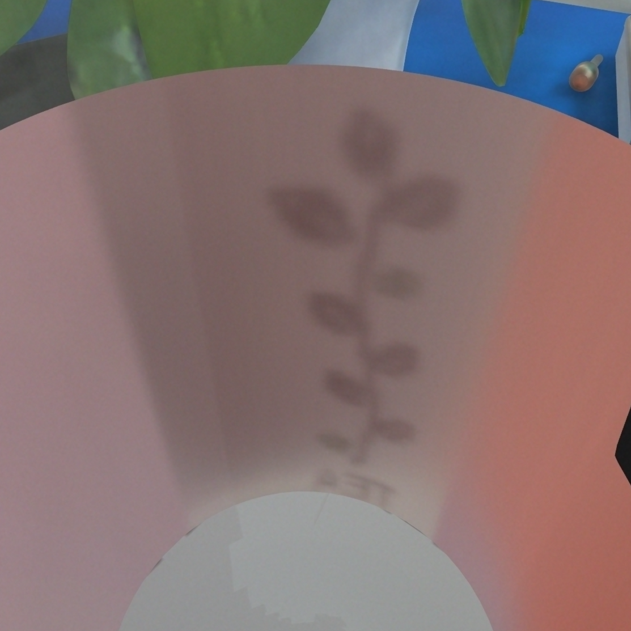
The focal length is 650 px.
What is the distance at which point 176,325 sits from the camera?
0.086 metres

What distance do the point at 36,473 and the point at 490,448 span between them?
0.191 feet

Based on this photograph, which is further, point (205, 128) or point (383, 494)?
point (383, 494)

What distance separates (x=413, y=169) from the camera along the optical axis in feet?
0.238

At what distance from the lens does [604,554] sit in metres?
0.068

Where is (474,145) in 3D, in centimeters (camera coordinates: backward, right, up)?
(-6.7, 1.6, 1.8)

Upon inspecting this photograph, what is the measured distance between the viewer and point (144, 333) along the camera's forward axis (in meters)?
0.083

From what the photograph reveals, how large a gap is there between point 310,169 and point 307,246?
0.037ft

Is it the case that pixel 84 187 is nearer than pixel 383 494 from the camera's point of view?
Yes

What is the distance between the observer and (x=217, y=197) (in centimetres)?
7.6

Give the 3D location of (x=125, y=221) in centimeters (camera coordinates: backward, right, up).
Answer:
(-7.3, -2.2, 1.1)

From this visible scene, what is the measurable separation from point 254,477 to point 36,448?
0.049 metres

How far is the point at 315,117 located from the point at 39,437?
0.048 m

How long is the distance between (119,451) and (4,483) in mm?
23

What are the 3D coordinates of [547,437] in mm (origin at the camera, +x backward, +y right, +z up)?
(-77, 27, -14)

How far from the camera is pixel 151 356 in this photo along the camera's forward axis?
8.6 cm

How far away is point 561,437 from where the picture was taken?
0.245 ft

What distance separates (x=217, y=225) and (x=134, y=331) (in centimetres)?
1.7

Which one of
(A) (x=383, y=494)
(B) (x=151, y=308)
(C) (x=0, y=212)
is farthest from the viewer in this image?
(A) (x=383, y=494)

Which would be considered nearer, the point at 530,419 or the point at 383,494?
the point at 530,419

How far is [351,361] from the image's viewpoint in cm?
9.6

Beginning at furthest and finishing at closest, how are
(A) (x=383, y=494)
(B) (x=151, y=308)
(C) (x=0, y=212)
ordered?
(A) (x=383, y=494), (B) (x=151, y=308), (C) (x=0, y=212)

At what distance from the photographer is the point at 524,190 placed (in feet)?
0.218
